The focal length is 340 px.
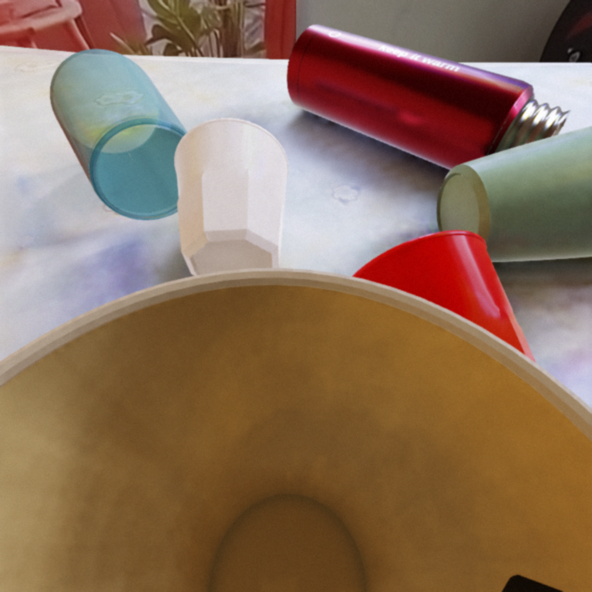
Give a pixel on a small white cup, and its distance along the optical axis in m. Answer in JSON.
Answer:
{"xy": [247, 228], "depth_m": 0.149}

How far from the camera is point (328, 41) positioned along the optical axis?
25.9 cm

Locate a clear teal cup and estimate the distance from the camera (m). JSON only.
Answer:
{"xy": [112, 116], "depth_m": 0.176}

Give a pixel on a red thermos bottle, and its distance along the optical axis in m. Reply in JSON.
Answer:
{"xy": [376, 75], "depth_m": 0.240}

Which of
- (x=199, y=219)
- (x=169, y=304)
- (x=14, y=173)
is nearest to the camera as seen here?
(x=169, y=304)

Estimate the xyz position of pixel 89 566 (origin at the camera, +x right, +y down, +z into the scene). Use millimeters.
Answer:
(-34, 45, 56)

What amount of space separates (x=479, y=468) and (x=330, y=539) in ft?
0.263

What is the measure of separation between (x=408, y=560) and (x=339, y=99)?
28.0 centimetres

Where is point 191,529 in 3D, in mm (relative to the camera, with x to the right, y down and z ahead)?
(-28, 62, 90)

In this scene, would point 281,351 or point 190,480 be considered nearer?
point 281,351

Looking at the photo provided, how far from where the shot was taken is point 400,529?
7.9cm

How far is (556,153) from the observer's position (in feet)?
0.527

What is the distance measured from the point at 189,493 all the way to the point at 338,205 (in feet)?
0.636

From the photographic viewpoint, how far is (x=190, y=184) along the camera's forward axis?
0.165 metres

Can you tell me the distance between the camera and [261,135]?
17.7 centimetres

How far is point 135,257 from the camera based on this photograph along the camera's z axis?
201mm

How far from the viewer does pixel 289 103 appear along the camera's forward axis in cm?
32.6

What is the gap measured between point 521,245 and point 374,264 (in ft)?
0.307

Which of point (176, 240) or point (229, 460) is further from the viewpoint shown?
point (176, 240)

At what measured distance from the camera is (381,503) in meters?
0.084
